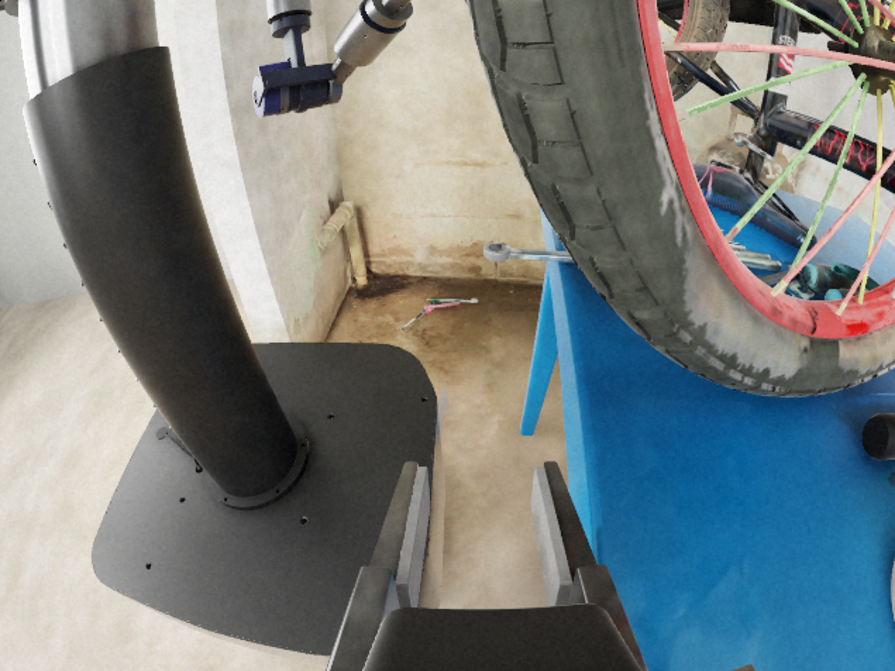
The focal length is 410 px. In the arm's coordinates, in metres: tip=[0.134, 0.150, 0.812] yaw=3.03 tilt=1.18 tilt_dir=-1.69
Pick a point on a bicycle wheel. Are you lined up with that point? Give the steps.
Bicycle wheel: pixel (572, 99)
Where the gripper would land, going straight down: (471, 662)
Error right in the image ≈ 0.026 m
Error up in the image ≈ 0.059 m
Image right, in the arm's axes = (cos(yaw), sin(yaw)) = (cos(3.03), sin(3.03)) = (-0.994, 0.111)
Image up, in the arm's axes = (-sin(yaw), cos(yaw)) = (-0.111, -0.994)
Move = error right × image right + error up × image up = 0.026 × (-0.994, 0.111) + 0.059 × (-0.111, -0.994) = (-0.032, -0.056) m
Goal = tip + move = (0.134, 0.150) + (-0.032, -0.056) = (0.102, 0.094) m
Length of the move = √((-0.032)² + (-0.056)²) = 0.064 m
Lined up (within 0.02 m)? 0.064 ≥ 0.02, so no
